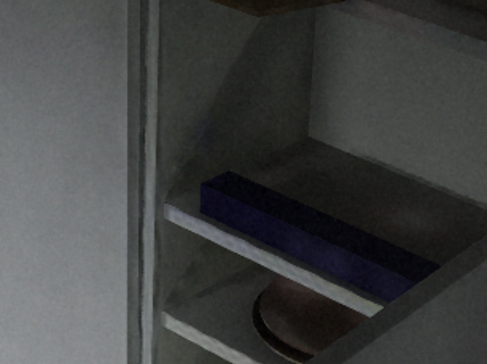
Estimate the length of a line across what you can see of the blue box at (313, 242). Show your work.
Physical span ≈ 5.4 cm
Edges: (304, 262), (326, 214)
Span in the image = √((326 - 304)² + (262 - 214)²) = 53 px
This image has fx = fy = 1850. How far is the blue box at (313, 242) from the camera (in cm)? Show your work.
Depth = focal length · physical span / span in the image = 1850 · 5.4 / 53 = 188.5 cm
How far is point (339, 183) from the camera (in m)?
1.996
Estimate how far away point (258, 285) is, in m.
2.068
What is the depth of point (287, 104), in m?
2.052
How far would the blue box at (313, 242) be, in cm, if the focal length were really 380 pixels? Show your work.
Depth = focal length · physical span / span in the image = 380 · 5.4 / 53 = 38.7 cm
